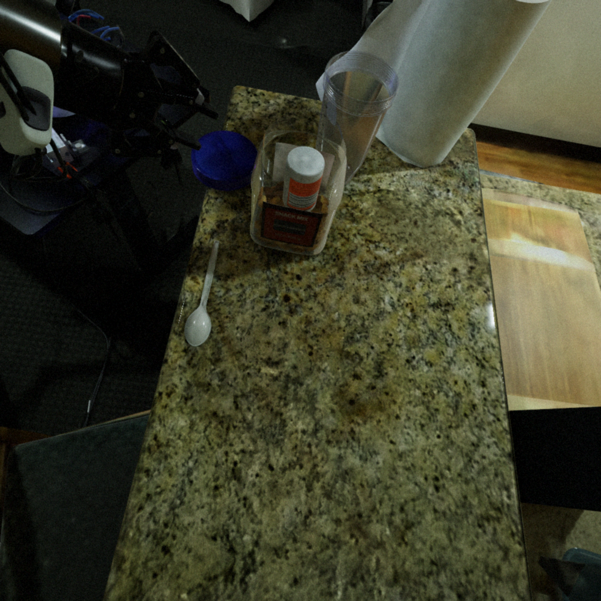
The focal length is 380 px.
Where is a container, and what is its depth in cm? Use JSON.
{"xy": [283, 222], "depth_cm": 53.2}
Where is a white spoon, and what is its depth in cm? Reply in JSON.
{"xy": [201, 332], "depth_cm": 52.9}
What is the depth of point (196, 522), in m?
0.45
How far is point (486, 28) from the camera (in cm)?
50.2
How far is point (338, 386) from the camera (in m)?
0.53
